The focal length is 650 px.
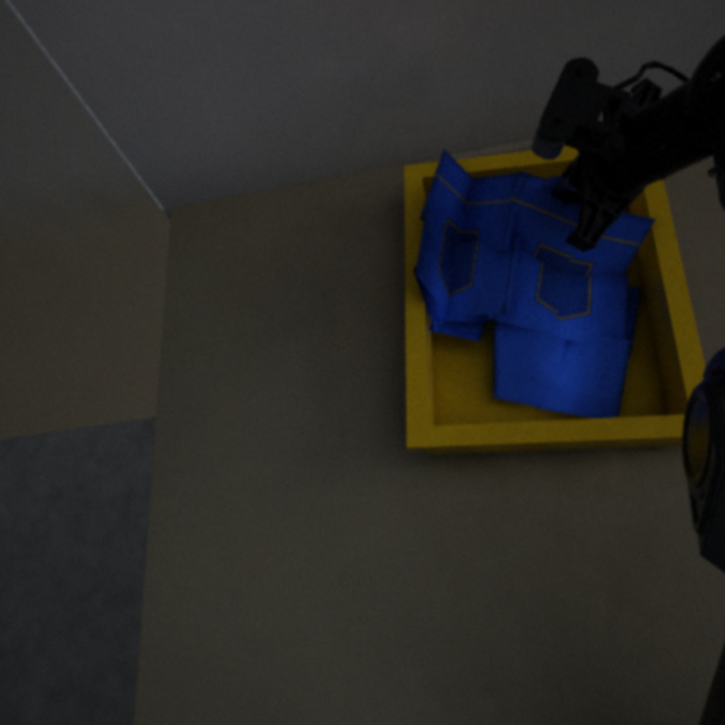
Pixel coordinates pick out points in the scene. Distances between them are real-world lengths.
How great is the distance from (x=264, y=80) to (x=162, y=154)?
0.182 m

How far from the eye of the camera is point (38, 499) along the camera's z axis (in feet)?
5.376

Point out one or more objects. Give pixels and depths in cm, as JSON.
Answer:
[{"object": "blue trousers", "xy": [547, 330], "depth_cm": 69.9}]

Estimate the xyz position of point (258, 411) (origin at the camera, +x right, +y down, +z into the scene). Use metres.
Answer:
(-0.125, 0.059, 0.778)

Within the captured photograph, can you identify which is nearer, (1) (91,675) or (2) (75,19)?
(2) (75,19)

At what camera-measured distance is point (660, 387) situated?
2.269 ft

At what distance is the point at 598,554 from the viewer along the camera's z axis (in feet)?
2.095

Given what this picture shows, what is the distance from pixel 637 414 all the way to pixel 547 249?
0.200 metres

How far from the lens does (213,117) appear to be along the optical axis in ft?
2.642

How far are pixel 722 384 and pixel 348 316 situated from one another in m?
0.538

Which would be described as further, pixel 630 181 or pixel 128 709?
pixel 128 709

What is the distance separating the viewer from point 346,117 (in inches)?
32.42

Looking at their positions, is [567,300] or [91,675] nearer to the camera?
[567,300]

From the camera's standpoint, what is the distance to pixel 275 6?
2.232ft

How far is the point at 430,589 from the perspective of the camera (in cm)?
65.6

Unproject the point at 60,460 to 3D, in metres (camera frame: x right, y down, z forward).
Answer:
(-0.782, 0.254, 1.674)

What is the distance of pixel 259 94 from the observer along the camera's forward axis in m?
0.780

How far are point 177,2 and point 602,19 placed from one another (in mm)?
467
